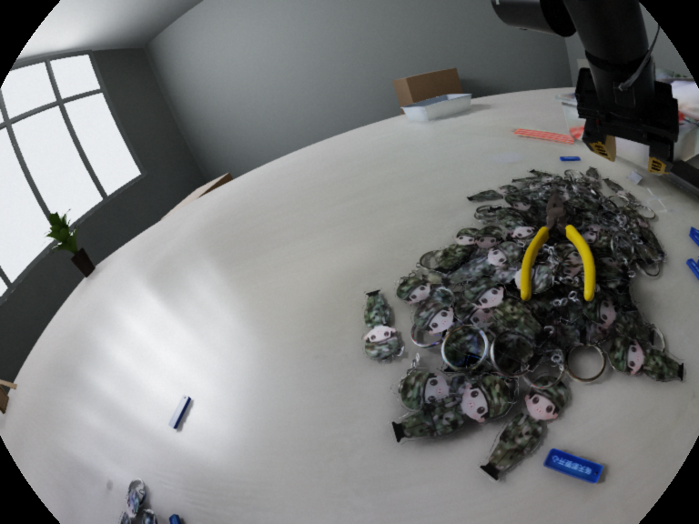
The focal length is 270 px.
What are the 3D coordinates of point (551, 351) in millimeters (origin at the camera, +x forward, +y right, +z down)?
(103, 100, 45)

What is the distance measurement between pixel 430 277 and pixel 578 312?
0.340ft

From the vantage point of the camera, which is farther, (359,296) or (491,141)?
(491,141)

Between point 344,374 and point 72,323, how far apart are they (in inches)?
34.33

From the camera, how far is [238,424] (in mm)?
139

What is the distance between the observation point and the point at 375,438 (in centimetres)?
11.3

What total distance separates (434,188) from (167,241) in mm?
638

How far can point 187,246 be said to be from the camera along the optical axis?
1.517 feet

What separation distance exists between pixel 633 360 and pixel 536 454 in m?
0.072

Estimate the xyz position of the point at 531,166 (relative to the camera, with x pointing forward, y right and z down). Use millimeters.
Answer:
(262, 223, -116)

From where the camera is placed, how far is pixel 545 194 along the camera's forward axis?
0.612 ft

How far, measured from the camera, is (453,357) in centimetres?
12.7

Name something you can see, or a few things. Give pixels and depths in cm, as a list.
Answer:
- yellow handled needle nose pliers [578,241]: 12.2 cm

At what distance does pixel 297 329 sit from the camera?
0.629ft

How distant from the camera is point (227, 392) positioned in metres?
0.163

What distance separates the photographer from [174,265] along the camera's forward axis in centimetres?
41.2

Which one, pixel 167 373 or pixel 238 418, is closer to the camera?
pixel 238 418

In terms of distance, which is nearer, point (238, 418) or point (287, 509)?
point (287, 509)
